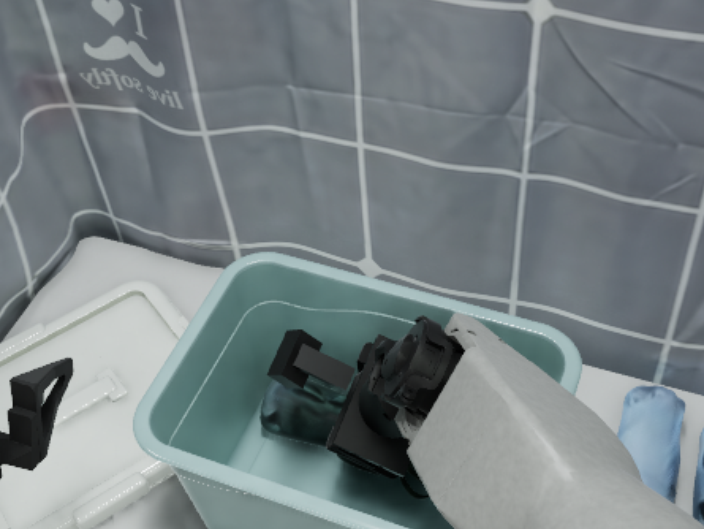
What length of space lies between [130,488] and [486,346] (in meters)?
0.405

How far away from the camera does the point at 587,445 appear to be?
1.849 feet

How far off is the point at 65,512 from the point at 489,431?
465mm

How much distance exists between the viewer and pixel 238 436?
0.912 m

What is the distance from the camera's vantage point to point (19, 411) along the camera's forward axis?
662mm

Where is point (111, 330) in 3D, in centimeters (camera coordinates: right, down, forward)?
(-25.4, 7.0, 101.6)

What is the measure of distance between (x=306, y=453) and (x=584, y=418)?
0.374 metres

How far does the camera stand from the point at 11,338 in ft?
3.298

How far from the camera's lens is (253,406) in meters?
0.933

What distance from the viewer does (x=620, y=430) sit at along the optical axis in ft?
2.890

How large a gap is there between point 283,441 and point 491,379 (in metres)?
0.376

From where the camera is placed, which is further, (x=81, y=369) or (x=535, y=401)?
(x=81, y=369)

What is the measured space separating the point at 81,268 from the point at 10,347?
0.138 m

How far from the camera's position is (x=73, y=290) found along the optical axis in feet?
3.529

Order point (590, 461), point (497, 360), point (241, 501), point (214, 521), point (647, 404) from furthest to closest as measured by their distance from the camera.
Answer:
1. point (647, 404)
2. point (214, 521)
3. point (241, 501)
4. point (497, 360)
5. point (590, 461)

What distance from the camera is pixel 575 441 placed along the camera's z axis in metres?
0.561

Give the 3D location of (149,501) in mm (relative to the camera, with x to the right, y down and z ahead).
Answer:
(-189, 221, 895)

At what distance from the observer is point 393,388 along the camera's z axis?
2.210ft

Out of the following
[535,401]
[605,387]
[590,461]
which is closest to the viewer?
[590,461]

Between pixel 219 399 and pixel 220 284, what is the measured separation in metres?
0.107

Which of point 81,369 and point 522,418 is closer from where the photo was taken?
point 522,418

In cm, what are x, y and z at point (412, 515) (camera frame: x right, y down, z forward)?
(5.4, 22.6, 86.6)

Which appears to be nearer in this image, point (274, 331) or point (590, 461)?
point (590, 461)
